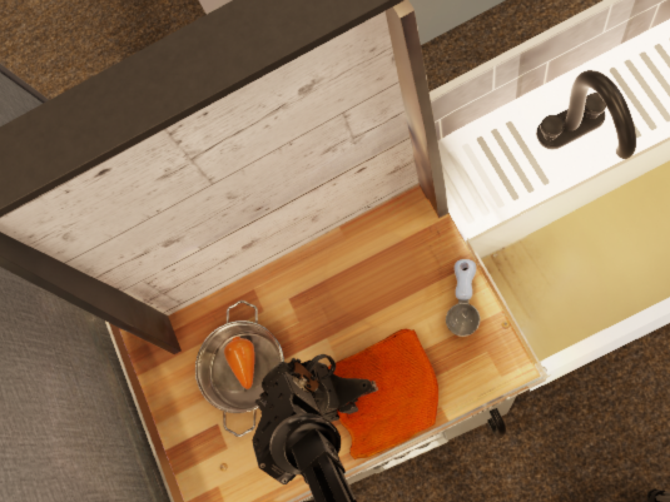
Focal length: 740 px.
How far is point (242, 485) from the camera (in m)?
0.782
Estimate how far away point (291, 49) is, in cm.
48.9
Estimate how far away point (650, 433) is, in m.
1.201
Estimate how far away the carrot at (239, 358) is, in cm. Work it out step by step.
Real size ≈ 4.8 cm
Opposite edges: (239, 337), (239, 381)
Size in the image = 381 - 337 = 44 px
Depth = focal length * real size / size in the image = 740 * 4.8 / 44 = 80.7 cm
